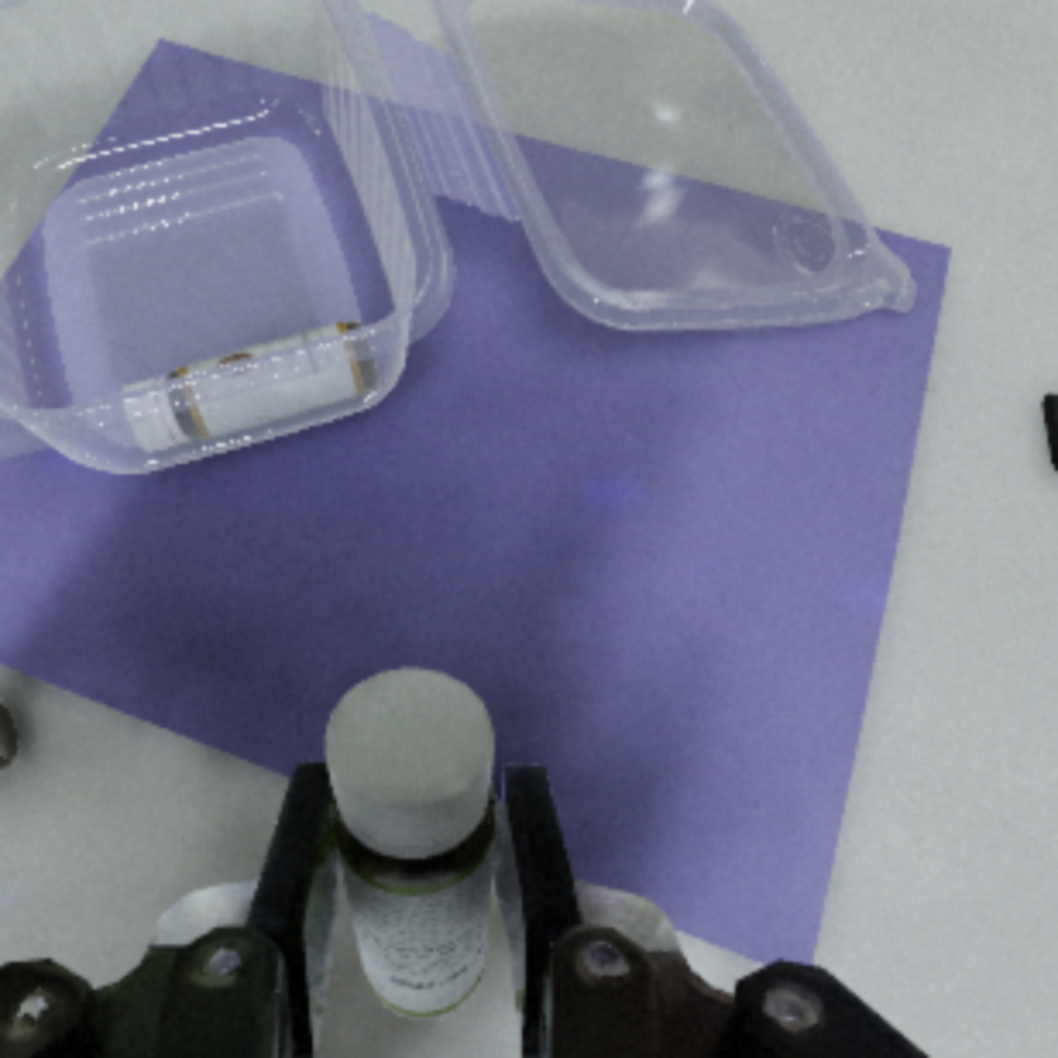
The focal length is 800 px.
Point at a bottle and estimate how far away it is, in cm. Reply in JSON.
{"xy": [434, 898], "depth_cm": 11.1}
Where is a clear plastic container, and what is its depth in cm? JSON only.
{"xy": [224, 135], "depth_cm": 32.0}
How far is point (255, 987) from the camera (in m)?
0.084
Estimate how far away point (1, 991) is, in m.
0.084
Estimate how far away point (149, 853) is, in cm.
23.2
